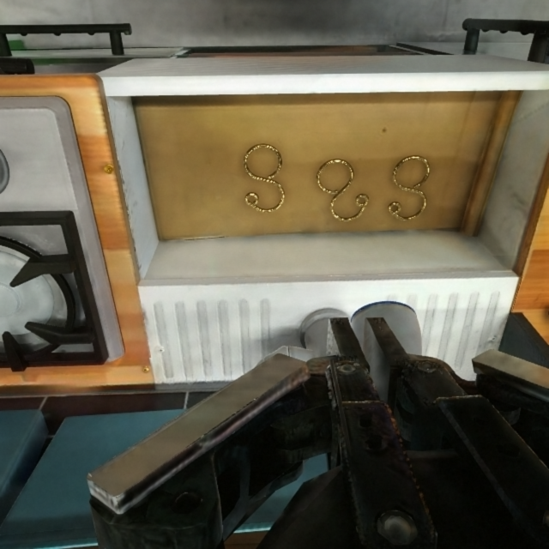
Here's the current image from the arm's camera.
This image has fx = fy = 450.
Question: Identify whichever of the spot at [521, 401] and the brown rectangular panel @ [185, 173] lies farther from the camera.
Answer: Of the pair the spot at [521, 401] and the brown rectangular panel @ [185, 173], the one farther out is the brown rectangular panel @ [185, 173].

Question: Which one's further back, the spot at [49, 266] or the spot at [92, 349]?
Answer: When the spot at [49, 266] and the spot at [92, 349] are compared by camera distance, the farther is the spot at [92, 349].

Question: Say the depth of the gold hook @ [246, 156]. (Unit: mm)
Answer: The distance from the camera to the gold hook @ [246, 156] is 413 millimeters.

